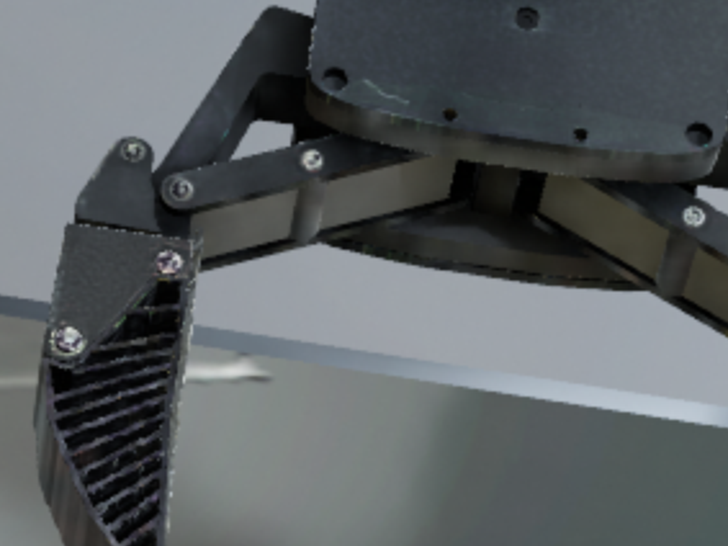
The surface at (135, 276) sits one hundred twenty-one centimetres from the camera.
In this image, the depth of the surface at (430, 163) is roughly one hundred twenty-three centimetres.
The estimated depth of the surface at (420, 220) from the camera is one hundred twenty-five centimetres.
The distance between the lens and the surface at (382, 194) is one hundred twenty-four centimetres.
